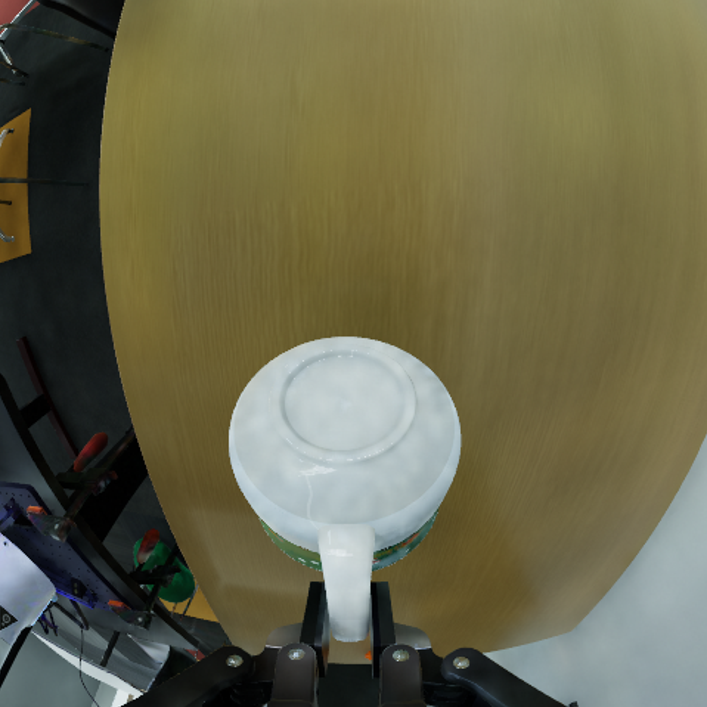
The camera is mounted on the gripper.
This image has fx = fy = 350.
Operator: Camera-wise, point [132, 256] or the white green cup at [328, 468], which is closer? Use a full sentence.
Robot: Of point [132, 256] and the white green cup at [328, 468], nearest the camera position is the white green cup at [328, 468].
Operator: How far off is point [620, 282] from whoever took this picture? Give it in inches. Use a full sentence.
Robot: Measured from the camera, point [620, 282] is 9.8 inches away.
Operator: What distance is point [343, 549] from the camera at? Give it in inches. Use a full sentence.
Robot: From the look of it, point [343, 549] is 4.3 inches from the camera.
Operator: What's farther from the viewpoint: point [220, 290] or point [99, 247]? Use a full sentence.
Robot: Of point [220, 290] and point [99, 247], the camera is farther from point [99, 247].
Operator: Which sits further from the lens, point [372, 416] or point [331, 39]? Use a full sentence.
Robot: Comparing point [372, 416] and point [331, 39], the more distant object is point [331, 39].
Operator: What is the distance between point [372, 416] and the white green cup at [328, 468], measured point to point? Give it in inches. Use a full sentence.
Robot: The Euclidean distance from point [372, 416] to the white green cup at [328, 468] measures 1.1 inches.
Operator: How far are point [331, 39] and point [220, 290] from each other? Give it in inches. Use a full sentence.
Robot: In the real scene, point [331, 39] and point [220, 290] are separated by 8.7 inches, point to point.
